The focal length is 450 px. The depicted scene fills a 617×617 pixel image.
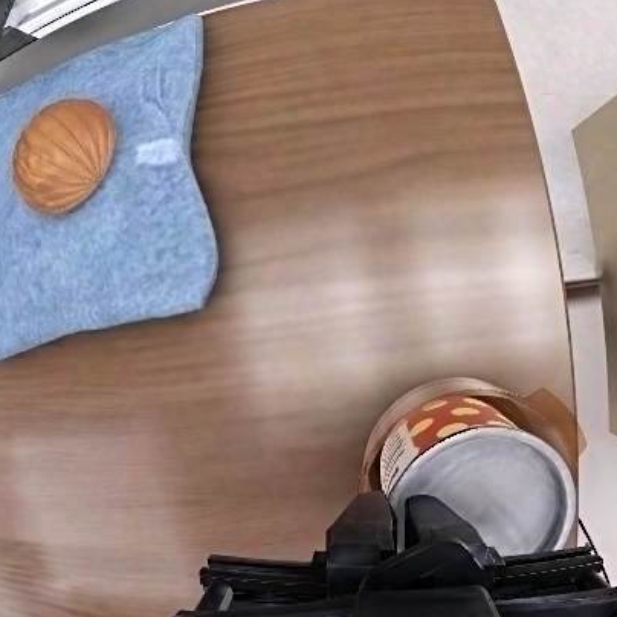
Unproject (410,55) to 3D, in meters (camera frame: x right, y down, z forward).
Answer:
(0.043, -0.117, 0.180)

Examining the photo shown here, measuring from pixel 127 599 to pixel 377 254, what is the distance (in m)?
0.234

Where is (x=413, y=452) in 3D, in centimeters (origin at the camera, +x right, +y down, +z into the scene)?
(3.3, 4.7, 13.7)

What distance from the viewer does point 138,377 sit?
200mm

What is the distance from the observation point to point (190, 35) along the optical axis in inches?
7.05

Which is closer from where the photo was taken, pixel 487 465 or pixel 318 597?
pixel 318 597

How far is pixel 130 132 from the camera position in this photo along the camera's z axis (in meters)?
0.180

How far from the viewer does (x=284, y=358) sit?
0.624 feet

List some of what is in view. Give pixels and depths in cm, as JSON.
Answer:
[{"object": "blue napkin", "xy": [150, 199], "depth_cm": 18.0}]

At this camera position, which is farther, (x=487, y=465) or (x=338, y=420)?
(x=338, y=420)

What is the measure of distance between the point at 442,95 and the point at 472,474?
6.18 inches

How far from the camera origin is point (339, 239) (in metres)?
0.186

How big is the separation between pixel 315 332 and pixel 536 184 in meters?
0.118

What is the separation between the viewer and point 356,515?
0.111 m

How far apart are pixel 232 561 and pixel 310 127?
168 millimetres

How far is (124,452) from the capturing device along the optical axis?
0.202 m

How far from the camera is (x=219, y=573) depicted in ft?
0.302

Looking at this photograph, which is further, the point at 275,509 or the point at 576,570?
the point at 275,509
